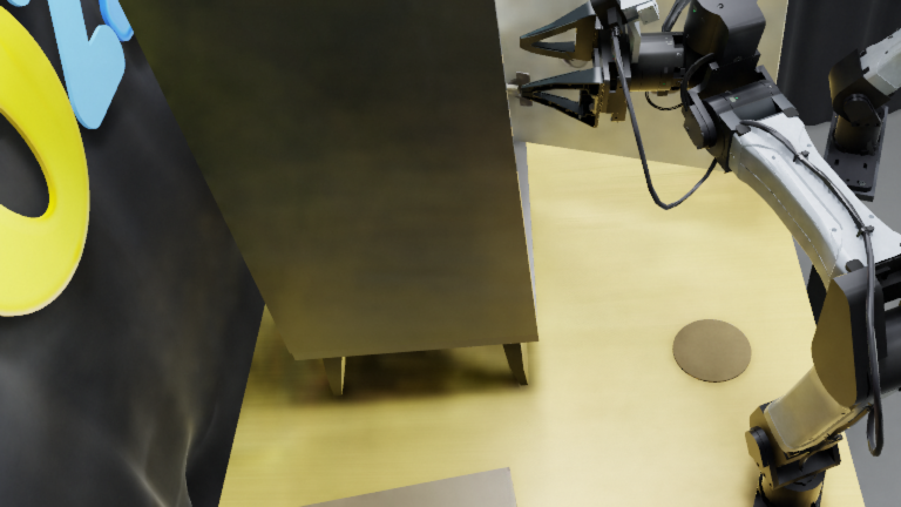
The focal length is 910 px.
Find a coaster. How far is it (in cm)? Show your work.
Position in the image: (723, 356)
Endpoints: (672, 350), (752, 350)
Apparent size = 752 - 672 = 80 px
Physical size: about 10.4 cm
Distance = focal length * physical size / apparent size = 910 * 10.4 / 80 = 118.3 cm
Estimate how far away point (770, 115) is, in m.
0.840
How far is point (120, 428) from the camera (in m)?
1.008
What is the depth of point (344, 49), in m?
0.808
